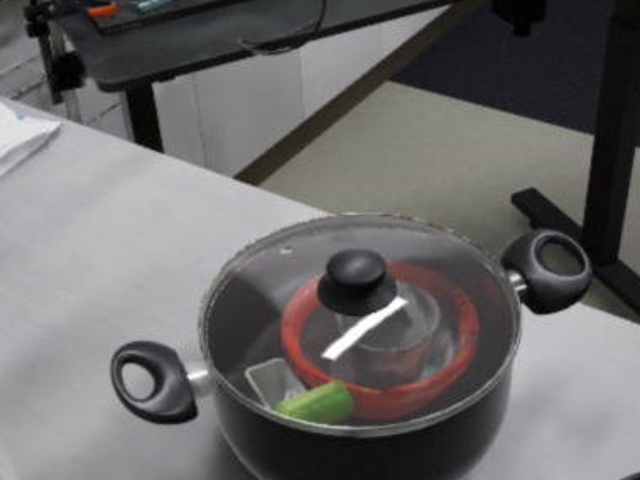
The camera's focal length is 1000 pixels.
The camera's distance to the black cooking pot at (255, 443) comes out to 0.72 m.
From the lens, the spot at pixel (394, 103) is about 3.08 m away.
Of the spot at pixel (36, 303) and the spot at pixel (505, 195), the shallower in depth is the spot at pixel (36, 303).
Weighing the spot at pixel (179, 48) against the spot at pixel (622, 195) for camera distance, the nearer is the spot at pixel (179, 48).
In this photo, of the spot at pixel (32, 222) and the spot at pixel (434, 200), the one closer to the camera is the spot at pixel (32, 222).
